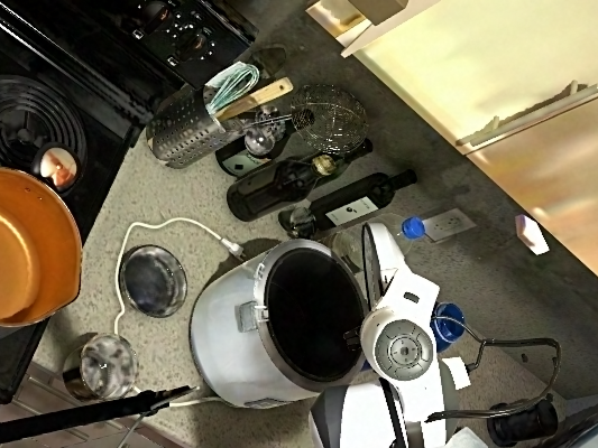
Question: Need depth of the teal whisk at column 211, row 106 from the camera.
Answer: The teal whisk at column 211, row 106 sits about 5.4 ft away.

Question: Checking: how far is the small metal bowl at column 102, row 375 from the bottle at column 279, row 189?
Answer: 1.5 ft

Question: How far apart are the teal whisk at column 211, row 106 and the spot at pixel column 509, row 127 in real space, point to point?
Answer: It's about 2.0 ft.

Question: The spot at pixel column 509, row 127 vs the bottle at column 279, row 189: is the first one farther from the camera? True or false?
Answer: False

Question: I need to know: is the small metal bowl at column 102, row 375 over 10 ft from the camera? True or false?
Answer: False

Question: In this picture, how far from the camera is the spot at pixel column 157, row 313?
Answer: Roughly 5.2 ft from the viewpoint.

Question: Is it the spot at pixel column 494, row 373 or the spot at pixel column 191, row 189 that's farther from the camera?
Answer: The more distant is the spot at pixel column 494, row 373.

